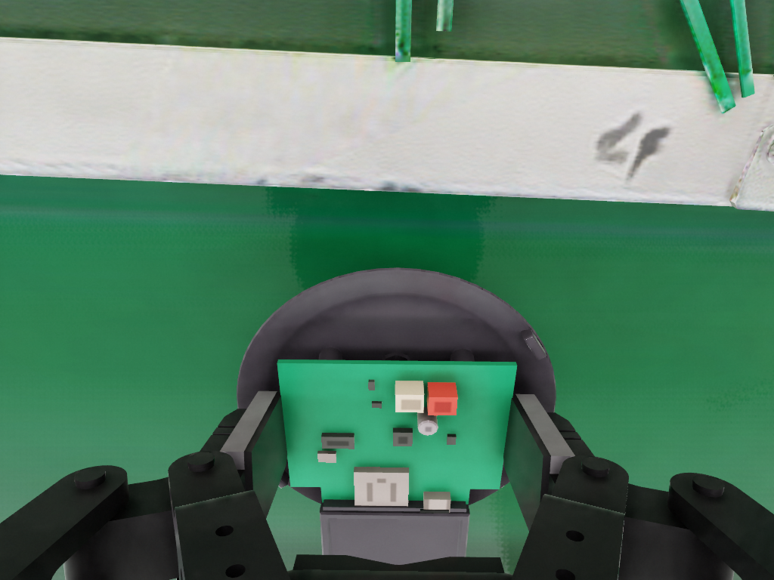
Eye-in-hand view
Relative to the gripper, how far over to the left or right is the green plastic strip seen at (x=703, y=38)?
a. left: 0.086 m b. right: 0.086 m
b. right: 0.086 m
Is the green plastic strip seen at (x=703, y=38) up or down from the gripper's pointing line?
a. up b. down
a. up
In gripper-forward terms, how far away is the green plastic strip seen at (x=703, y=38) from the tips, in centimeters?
2.6 cm.
